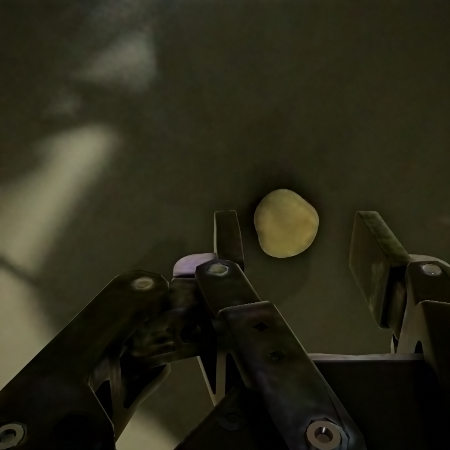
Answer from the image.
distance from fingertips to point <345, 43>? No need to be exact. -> 7 centimetres
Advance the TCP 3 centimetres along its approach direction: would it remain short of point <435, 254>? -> nope
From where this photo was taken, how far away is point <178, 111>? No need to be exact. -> 17 centimetres
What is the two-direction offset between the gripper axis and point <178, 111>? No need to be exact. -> 4 centimetres to the left, 4 centimetres up
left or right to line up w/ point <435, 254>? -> right
